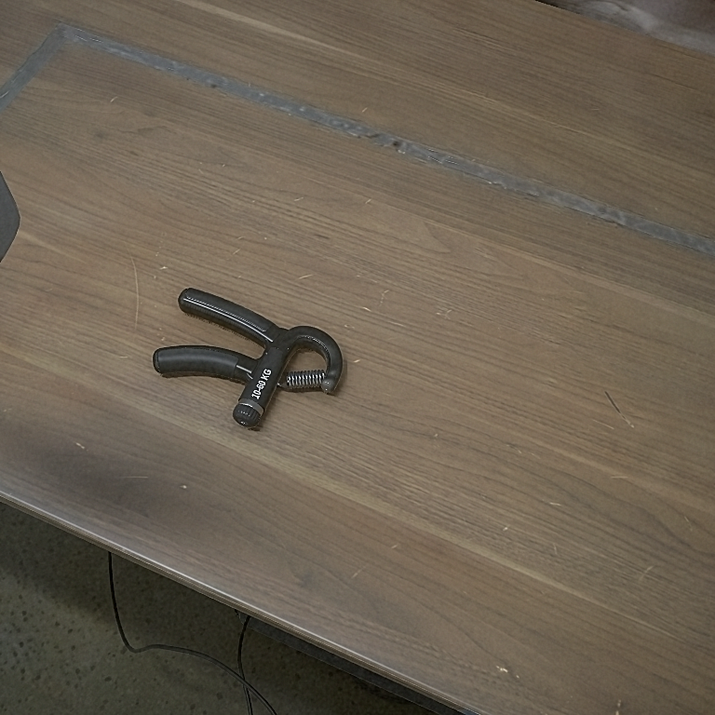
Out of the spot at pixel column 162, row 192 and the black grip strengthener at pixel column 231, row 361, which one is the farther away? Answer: the spot at pixel column 162, row 192
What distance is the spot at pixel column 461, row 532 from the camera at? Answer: 660mm
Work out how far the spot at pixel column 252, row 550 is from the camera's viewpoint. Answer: 645mm
